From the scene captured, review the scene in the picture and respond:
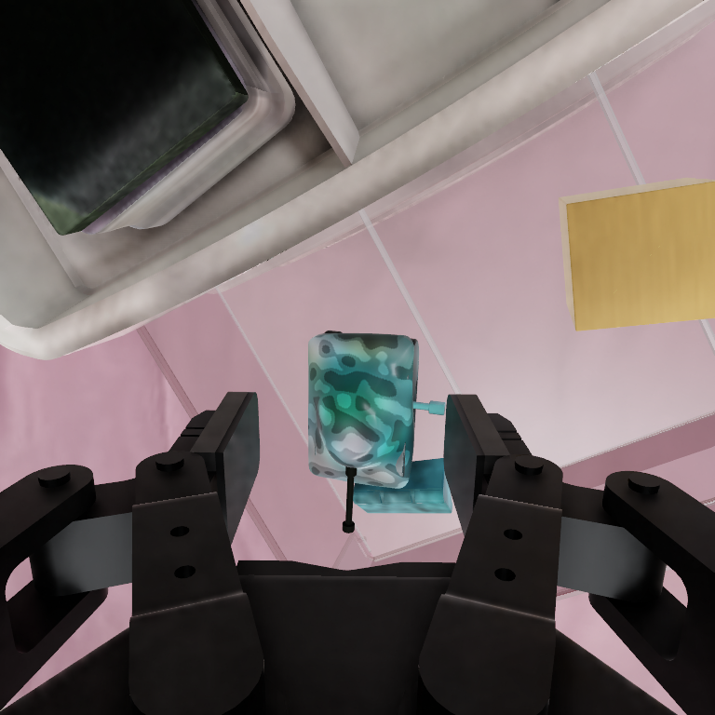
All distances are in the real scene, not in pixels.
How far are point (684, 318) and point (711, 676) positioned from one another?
9.0cm

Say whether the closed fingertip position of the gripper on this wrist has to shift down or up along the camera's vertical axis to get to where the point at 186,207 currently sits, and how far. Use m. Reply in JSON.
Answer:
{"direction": "up", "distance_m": 0.054}

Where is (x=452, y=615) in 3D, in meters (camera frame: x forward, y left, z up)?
(0.063, -0.010, -0.027)

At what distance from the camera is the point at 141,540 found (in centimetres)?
7.9

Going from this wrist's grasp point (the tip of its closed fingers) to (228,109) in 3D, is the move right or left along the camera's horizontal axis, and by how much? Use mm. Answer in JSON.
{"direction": "left", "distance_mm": 21}

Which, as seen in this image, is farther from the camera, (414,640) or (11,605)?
(11,605)

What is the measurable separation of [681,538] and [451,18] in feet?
0.33

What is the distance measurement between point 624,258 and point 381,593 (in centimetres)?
10.8

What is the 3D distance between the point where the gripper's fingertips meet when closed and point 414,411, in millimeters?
60

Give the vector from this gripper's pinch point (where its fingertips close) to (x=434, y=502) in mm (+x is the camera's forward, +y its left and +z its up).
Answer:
(50, -27, -29)

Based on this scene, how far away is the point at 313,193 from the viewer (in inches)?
4.47

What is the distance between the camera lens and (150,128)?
10.7 centimetres

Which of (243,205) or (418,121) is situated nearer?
(418,121)

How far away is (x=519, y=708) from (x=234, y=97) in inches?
3.77

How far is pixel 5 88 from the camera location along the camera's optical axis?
0.366ft

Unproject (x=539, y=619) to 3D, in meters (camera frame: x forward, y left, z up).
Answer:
(0.063, -0.019, -0.027)

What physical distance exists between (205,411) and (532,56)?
102 millimetres

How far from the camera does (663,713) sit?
0.203 ft

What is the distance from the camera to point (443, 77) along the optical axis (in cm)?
12.0

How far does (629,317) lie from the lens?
152 millimetres

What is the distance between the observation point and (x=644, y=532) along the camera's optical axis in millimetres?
95

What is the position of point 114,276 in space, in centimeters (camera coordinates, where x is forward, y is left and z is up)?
(15.3, 6.2, 2.0)

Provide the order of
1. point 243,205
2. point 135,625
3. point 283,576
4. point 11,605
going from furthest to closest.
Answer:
1. point 243,205
2. point 11,605
3. point 283,576
4. point 135,625

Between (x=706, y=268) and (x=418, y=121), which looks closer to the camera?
(x=418, y=121)

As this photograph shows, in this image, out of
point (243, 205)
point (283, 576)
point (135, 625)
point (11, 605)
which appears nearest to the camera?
point (135, 625)

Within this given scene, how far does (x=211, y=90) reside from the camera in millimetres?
102
